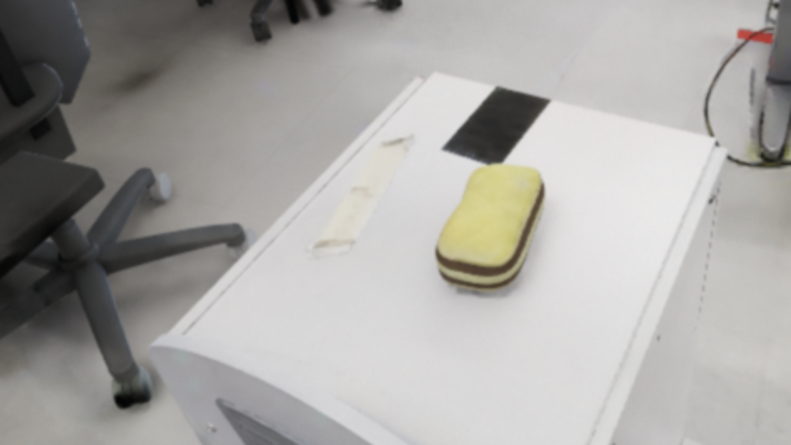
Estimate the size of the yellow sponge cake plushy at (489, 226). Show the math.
Actual size ≈ 8.2 cm
Edge pixels: (467, 288), (512, 163)
Size in the image = √((512 − 467)² + (288 − 163)²) = 133 px
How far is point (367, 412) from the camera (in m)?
0.394
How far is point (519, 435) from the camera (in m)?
0.378
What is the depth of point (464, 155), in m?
0.550
